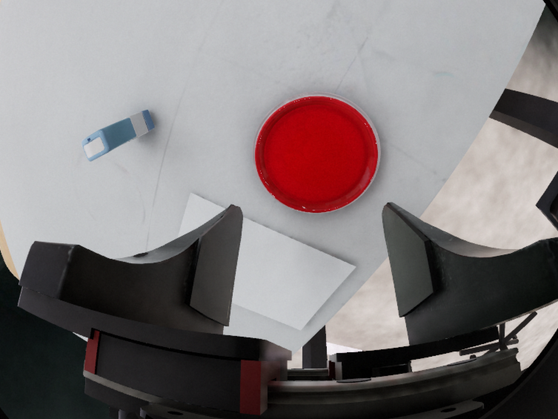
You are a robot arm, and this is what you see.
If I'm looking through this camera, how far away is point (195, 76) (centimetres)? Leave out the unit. 15.4
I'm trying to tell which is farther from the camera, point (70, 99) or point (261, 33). point (70, 99)
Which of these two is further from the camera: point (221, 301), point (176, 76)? point (176, 76)
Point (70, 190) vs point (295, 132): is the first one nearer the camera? No.
